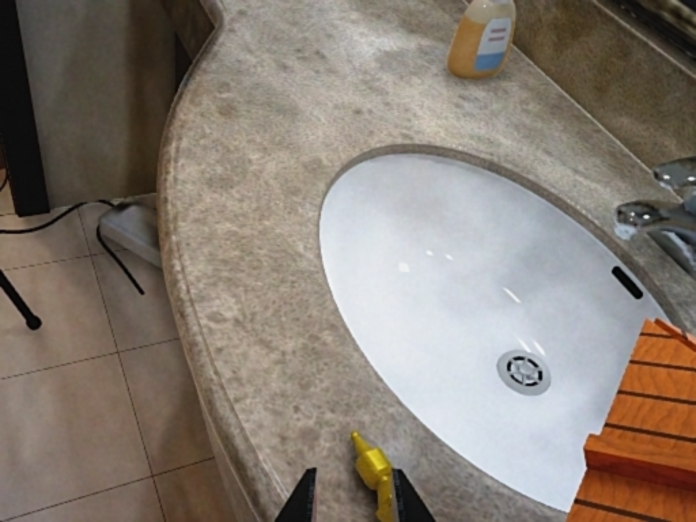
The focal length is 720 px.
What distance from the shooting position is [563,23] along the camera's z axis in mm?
944

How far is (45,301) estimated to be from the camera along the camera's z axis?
158.3 cm

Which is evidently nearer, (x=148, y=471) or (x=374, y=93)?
(x=374, y=93)

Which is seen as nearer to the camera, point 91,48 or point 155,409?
point 155,409

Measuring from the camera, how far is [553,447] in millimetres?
741

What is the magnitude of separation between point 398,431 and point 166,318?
45.21 inches

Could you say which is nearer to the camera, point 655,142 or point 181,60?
point 655,142

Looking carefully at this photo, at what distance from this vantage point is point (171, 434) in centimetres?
140.1

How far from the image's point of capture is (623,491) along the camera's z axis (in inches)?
12.15

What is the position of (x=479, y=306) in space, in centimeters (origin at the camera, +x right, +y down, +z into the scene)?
(15.9, 5.5, 87.0)

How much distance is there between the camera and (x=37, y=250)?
5.525 ft

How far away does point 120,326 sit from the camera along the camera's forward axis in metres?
1.565

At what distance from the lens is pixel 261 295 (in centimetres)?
61.9

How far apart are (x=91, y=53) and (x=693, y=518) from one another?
1534 millimetres

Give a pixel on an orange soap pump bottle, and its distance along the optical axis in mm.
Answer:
(476, 36), 902 mm

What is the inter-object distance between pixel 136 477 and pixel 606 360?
0.911 m

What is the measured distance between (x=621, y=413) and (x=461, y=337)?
48.8 centimetres

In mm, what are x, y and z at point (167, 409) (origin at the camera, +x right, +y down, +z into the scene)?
(-362, 299, 1438)
